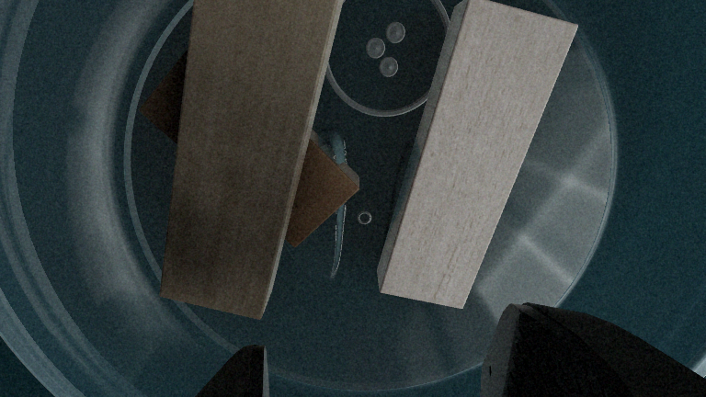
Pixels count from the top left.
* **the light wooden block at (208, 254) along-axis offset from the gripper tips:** 2 cm
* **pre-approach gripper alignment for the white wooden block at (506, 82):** 4 cm to the right, 6 cm up
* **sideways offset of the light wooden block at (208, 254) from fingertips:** 4 cm to the left
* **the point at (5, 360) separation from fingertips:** 18 cm
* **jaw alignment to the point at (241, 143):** 3 cm to the left, 5 cm up
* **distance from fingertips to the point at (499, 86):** 8 cm
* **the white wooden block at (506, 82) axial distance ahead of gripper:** 3 cm
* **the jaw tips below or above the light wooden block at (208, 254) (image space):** below
